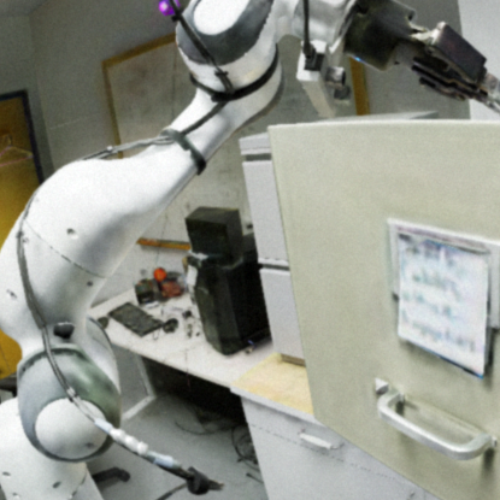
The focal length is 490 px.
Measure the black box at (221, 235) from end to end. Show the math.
Real span ≈ 22.2 cm
Opposite edges: (189, 242), (243, 232)
Span in the image = √((243 − 189)² + (242 − 232)²) = 55 px
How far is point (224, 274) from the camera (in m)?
1.84
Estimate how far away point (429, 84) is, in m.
0.49
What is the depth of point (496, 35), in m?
1.23
